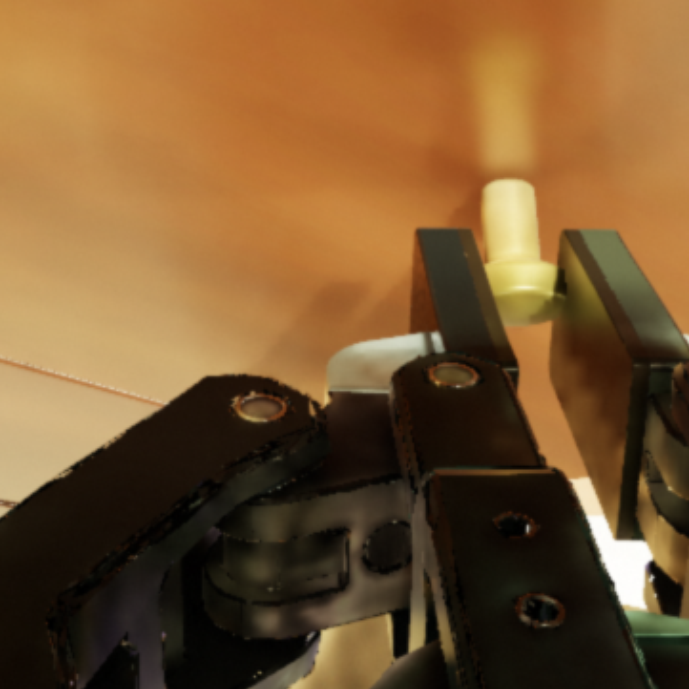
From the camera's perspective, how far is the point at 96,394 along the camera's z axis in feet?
0.889

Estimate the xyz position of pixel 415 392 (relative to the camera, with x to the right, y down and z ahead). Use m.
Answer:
(0.006, 0.004, 0.122)

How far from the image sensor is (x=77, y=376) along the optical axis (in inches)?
10.10

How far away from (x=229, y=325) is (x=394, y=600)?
108 millimetres

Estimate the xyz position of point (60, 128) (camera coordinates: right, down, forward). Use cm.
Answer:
(-3.4, -2.6, 15.5)

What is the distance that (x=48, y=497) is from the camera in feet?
0.346

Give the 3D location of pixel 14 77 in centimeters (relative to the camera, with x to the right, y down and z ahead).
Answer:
(-3.7, -3.0, 14.3)

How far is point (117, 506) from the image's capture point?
0.105 metres

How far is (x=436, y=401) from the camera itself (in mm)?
121

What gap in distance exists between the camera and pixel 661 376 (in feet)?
0.442

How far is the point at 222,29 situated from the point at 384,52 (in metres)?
0.018

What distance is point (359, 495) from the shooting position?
119mm

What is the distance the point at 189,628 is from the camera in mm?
127

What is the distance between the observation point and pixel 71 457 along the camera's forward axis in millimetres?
325
